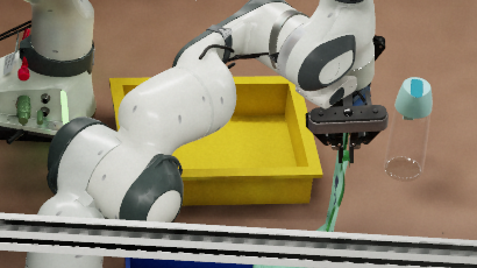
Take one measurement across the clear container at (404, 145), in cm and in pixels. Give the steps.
Actual span ≈ 7.2 cm
Edge pixels: (387, 142), (426, 149)
Apparent span = √((426 − 387)² + (149 − 142)²) = 40 px
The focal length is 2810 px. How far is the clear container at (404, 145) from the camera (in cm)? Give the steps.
Depth = focal length × actual span ÷ apparent span = 2810 × 7.2 ÷ 40 = 505.8 cm
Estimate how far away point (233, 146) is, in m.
5.166
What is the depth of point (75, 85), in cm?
507.9
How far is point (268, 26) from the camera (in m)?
4.231
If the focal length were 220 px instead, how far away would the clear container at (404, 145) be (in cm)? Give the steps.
Depth = focal length × actual span ÷ apparent span = 220 × 7.2 ÷ 40 = 39.6 cm
